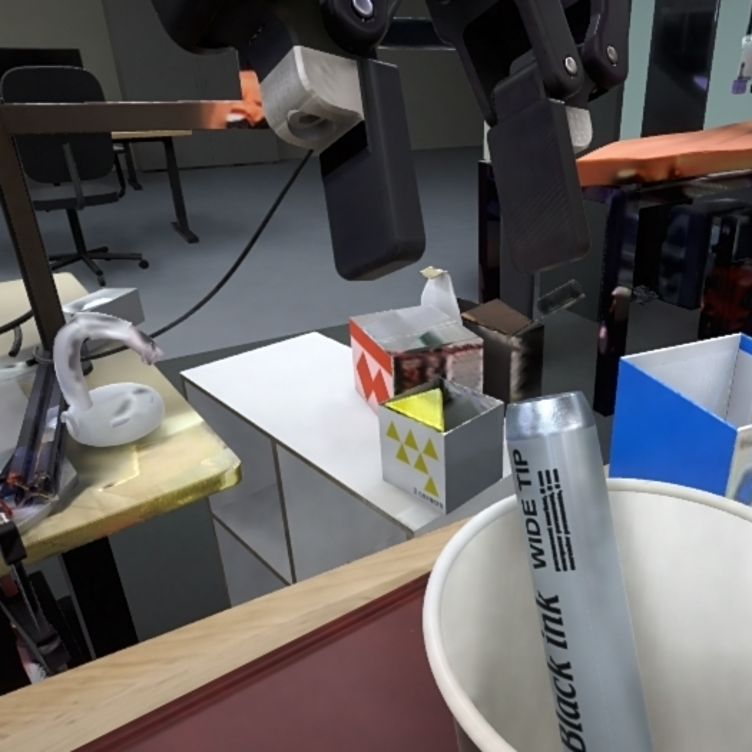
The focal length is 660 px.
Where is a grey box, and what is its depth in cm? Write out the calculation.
Position in the image: (424, 431)
Edge pixels: (381, 446), (504, 446)
Size in the image = 504 - 381 = 123 px
True size ≈ 16.1 cm
Distance = focal length × true size / size in the image = 660 × 16.1 / 123 = 86.4 cm
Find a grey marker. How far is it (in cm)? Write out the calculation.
Position in the image: (565, 572)
Edge pixels: (537, 607), (625, 591)
Size in the image = √((625 - 537)² + (607 - 591)²) = 89 px
True size ≈ 2.0 cm
Distance = focal length × true size / size in the image = 660 × 2.0 / 89 = 14.8 cm
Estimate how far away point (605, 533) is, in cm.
14.4
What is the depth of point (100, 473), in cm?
60.8
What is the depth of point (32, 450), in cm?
58.5
